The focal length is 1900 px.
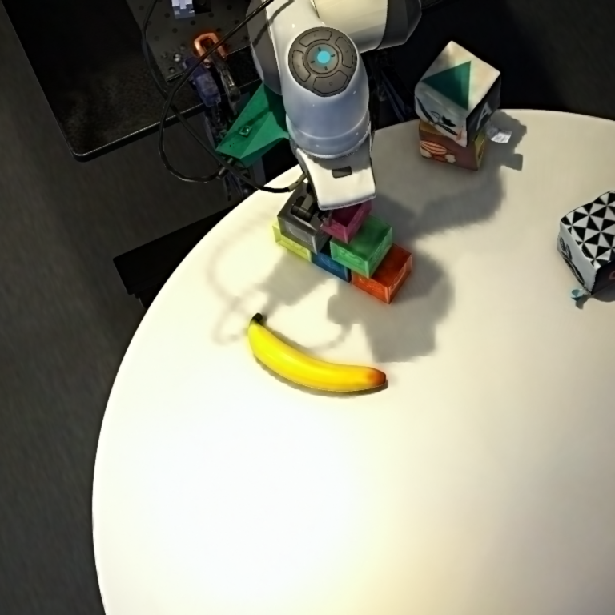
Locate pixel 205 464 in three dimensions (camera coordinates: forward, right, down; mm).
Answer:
(2266, -122, 187)

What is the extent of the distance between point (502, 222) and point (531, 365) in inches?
7.57

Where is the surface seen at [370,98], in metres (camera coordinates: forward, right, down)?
(3.270, 0.108, -0.360)

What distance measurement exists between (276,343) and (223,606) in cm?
32.0

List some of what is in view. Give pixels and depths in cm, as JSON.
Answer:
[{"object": "red-orange block", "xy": [387, 287], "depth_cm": 227.8}, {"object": "yellow banana", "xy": [292, 371], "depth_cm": 226.7}]

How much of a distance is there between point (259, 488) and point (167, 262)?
85.5 cm

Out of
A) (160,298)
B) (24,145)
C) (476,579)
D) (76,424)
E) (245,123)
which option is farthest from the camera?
(24,145)

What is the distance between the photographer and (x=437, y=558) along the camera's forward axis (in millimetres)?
2207

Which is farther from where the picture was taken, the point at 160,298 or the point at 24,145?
the point at 24,145

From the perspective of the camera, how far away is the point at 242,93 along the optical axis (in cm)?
240.7

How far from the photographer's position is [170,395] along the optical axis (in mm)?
2300

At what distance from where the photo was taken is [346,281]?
234.0 centimetres

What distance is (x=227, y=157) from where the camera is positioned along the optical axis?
2.05 metres

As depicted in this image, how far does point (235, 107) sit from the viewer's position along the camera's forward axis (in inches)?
94.20

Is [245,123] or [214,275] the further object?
[214,275]

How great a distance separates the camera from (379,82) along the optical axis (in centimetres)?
249.2

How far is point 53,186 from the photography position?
3.24 metres

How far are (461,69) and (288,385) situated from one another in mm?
433
